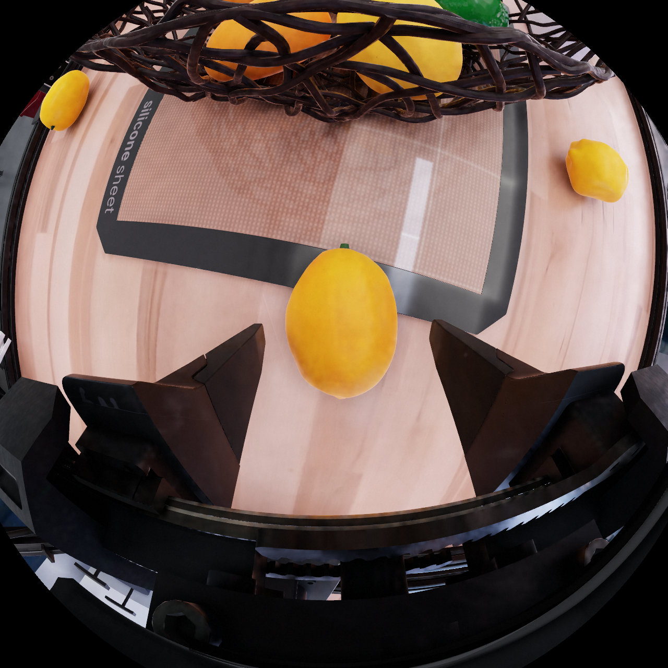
Depth to the orange yellow fruit @ (x=331, y=310), please.
3.8 in
How far is the surface at (x=242, y=87) from me, looking through this camera?
2.8 in
For this image, determine the depth of the dark brown wire basket @ (x=330, y=102).
4.4 in
